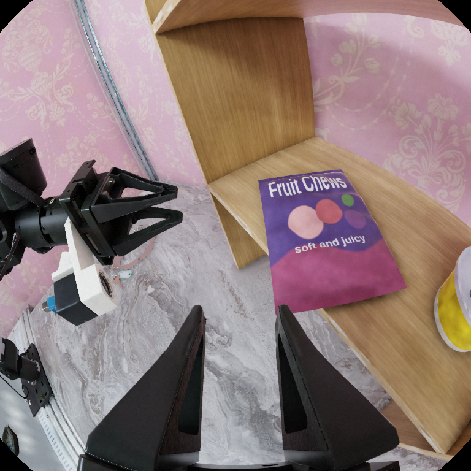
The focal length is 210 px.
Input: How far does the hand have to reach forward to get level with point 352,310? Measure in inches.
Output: 0.7 inches
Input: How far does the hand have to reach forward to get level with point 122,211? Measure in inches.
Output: 3.5 inches
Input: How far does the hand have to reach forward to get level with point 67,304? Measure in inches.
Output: 0.2 inches
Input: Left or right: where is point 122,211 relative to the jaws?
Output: left
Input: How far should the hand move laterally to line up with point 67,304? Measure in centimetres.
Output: 12.0 centimetres to the left
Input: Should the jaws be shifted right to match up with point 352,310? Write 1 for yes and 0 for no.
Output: 1
